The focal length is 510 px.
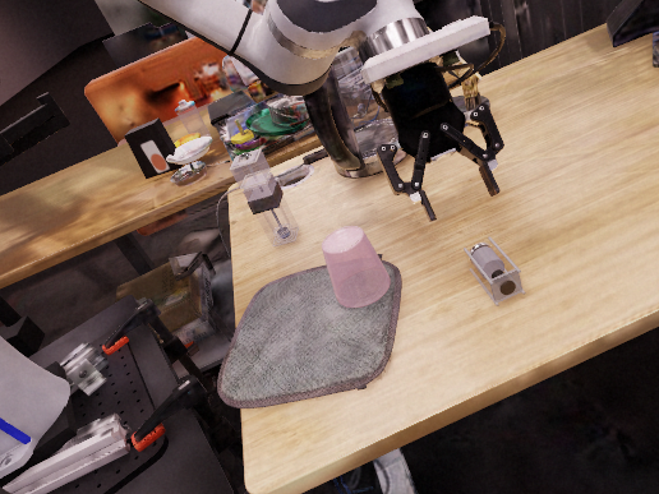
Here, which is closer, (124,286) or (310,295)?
(310,295)

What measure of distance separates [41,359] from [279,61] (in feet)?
2.37

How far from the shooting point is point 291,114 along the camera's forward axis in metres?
1.43

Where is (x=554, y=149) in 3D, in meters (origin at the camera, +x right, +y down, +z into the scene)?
(0.352, -0.151, 0.772)

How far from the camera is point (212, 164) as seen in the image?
1487 mm

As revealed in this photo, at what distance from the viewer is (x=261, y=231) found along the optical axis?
912mm

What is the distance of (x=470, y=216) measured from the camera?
2.351ft

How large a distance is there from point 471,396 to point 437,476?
2.768 ft

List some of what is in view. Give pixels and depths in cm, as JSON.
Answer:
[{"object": "small gray dispenser", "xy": [498, 286], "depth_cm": 54.8}, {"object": "clear rectangular container", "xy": [256, 181], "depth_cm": 78.0}, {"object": "gray cloth mat", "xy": [309, 326], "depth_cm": 65.3}]

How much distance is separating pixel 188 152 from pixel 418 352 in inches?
49.21

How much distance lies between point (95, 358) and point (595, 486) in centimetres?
101.9

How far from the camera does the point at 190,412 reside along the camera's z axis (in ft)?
2.35

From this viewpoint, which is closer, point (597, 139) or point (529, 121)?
point (597, 139)

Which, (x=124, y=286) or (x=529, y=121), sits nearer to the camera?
(x=529, y=121)

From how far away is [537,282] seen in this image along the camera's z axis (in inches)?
22.36

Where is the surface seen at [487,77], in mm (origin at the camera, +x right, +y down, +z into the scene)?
(348, -374, 1102)

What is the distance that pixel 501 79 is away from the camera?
3.488ft

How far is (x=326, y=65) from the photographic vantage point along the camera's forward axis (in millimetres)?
625
